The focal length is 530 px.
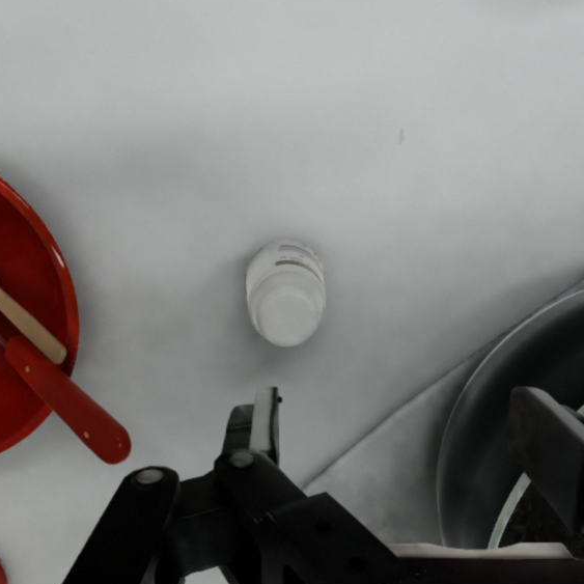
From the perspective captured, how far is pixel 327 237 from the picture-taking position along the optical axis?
0.292m

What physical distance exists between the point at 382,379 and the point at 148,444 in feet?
0.484

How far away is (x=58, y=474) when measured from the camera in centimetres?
32.5

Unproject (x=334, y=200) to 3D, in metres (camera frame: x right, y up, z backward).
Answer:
(0.023, 0.050, -0.287)

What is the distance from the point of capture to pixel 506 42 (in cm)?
26.9

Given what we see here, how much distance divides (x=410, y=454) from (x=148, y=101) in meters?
0.252

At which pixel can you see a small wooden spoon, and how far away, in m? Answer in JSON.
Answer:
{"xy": [24, 321], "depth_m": 0.250}

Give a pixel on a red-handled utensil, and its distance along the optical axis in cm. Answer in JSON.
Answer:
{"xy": [99, 428], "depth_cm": 22.1}

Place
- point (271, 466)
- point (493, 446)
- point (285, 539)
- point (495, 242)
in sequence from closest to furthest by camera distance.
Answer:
point (285, 539) → point (271, 466) → point (493, 446) → point (495, 242)

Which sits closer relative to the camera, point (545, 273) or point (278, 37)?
point (278, 37)

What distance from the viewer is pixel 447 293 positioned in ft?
0.992

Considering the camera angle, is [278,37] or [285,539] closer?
[285,539]

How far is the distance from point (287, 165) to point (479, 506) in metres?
0.189

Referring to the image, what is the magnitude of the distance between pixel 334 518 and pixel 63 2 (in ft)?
0.911

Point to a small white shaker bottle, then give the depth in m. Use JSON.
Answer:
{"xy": [278, 307], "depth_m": 0.227}

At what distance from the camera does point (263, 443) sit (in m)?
0.121

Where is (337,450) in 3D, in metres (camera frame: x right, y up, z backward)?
(0.028, -0.098, -0.326)

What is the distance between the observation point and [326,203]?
28.8 centimetres

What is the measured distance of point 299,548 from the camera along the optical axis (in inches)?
3.18

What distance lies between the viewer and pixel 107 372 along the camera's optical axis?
0.309 m
